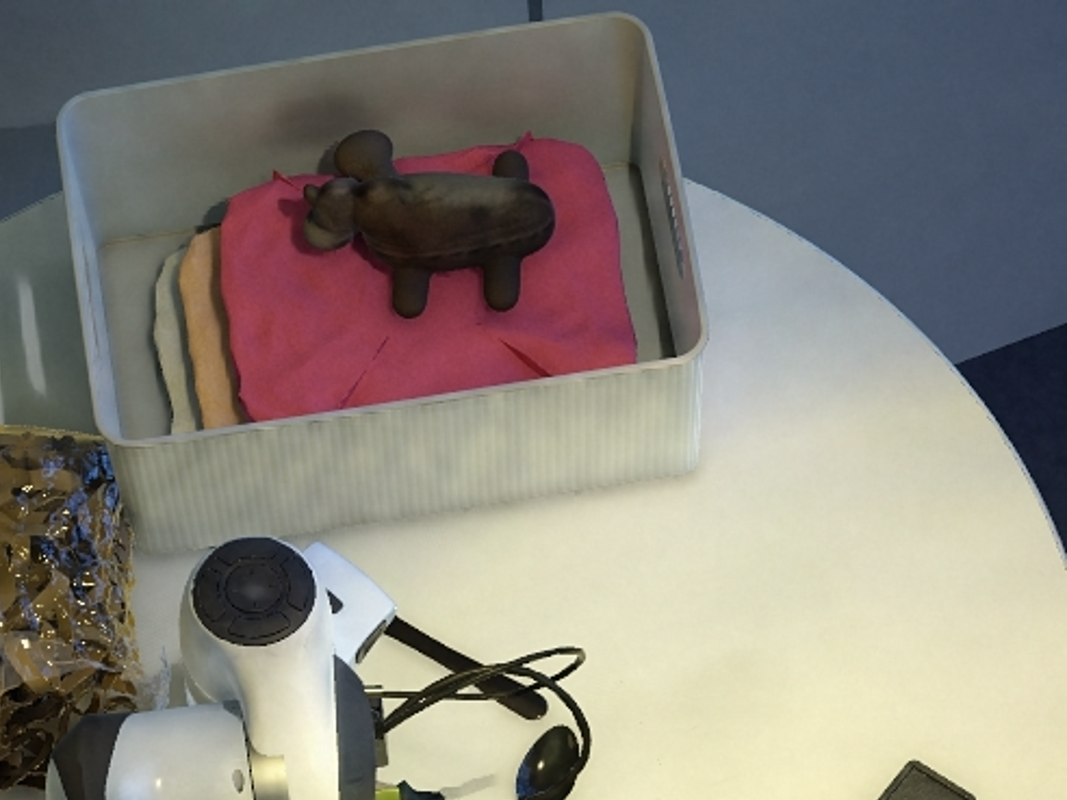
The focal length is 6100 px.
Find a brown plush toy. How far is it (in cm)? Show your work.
Pixel: (484, 228)
Edge pixels: (308, 212), (543, 246)
Size in the image = sqrt((543 - 308)^2 + (246 - 212)^2) = 237 px
Physical size: about 15.0 cm
Depth = focal length * physical size / size in the image = 6100 * 15.0 / 237 = 386.1 cm
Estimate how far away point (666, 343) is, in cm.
392.5
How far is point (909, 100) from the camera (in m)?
4.784
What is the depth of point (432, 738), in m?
3.800
